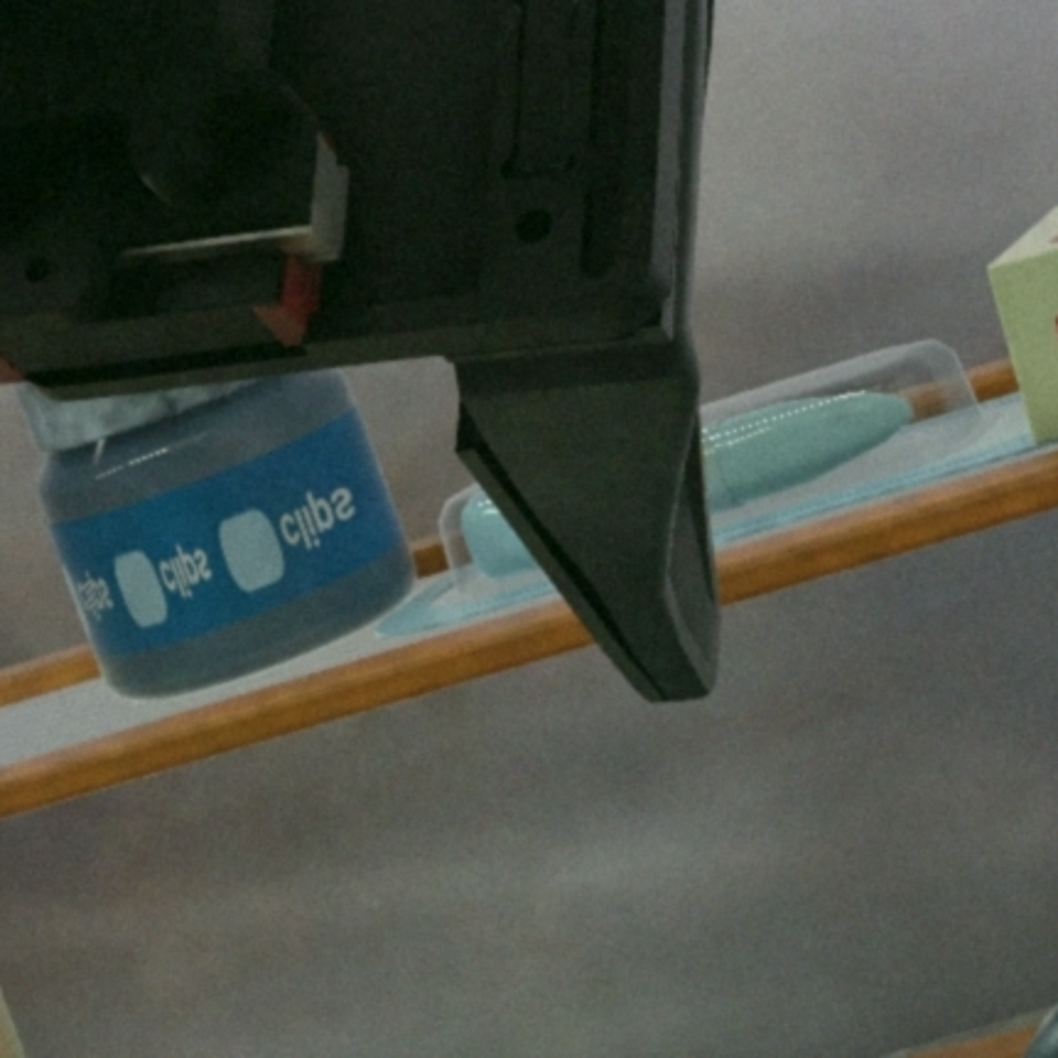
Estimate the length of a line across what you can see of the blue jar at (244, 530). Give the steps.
True size ≈ 6.6 cm
Opposite edges: (71, 591), (385, 482)
Apparent size = √((385 − 71)² + (591 − 482)²) = 332 px
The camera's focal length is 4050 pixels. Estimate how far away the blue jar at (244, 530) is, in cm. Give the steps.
Distance = focal length × true size ÷ apparent size = 4050 × 6.6 ÷ 332 = 80.5 cm
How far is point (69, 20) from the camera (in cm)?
34.3
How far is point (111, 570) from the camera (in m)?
0.798
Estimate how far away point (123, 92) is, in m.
0.338
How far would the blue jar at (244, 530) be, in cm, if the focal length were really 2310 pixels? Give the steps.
Distance = focal length × true size ÷ apparent size = 2310 × 6.6 ÷ 332 = 45.9 cm
